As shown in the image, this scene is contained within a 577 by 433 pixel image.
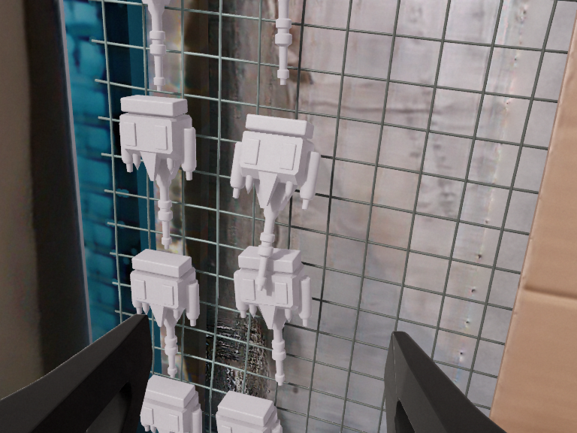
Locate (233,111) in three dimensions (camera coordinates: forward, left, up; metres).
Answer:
(0.263, 0.028, 0.053)

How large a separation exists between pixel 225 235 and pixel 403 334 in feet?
0.61

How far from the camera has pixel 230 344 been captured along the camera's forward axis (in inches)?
12.22

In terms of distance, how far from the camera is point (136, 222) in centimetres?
24.6

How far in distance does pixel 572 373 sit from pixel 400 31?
0.15 metres

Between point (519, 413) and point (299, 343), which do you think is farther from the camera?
point (299, 343)

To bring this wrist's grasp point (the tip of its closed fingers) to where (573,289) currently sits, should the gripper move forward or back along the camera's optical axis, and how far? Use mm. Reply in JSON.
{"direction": "forward", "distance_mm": 68}

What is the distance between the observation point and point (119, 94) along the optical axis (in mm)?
227

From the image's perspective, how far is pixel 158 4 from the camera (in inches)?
7.72

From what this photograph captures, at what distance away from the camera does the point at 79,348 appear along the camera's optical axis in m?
0.30

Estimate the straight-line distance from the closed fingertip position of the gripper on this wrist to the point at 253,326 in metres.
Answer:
0.19

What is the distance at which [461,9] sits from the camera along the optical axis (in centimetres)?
21.6

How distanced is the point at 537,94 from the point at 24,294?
0.25 metres

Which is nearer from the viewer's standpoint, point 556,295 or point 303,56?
point 556,295

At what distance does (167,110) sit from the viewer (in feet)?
0.66

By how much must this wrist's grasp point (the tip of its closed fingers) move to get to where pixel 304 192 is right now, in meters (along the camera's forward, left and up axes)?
(0.074, -0.010, 0.038)

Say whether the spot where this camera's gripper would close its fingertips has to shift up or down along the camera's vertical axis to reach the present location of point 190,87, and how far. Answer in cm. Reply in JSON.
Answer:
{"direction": "up", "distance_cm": 8.4}

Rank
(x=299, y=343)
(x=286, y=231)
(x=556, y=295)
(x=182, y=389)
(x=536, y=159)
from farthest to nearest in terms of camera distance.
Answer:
1. (x=299, y=343)
2. (x=286, y=231)
3. (x=182, y=389)
4. (x=536, y=159)
5. (x=556, y=295)

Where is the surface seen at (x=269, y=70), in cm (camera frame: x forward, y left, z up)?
(25.0, 0.9, 7.0)

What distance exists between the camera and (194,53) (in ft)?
0.68

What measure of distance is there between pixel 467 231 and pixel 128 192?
0.526ft

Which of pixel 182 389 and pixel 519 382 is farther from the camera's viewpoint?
pixel 182 389

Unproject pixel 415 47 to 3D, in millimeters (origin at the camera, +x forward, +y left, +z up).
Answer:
(226, -55, 74)

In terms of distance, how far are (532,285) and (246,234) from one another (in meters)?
0.15

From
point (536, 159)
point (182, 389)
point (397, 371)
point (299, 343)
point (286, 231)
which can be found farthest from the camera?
point (299, 343)

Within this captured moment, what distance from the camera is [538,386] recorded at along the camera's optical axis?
20.2cm

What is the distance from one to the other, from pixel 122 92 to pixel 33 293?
0.11 m
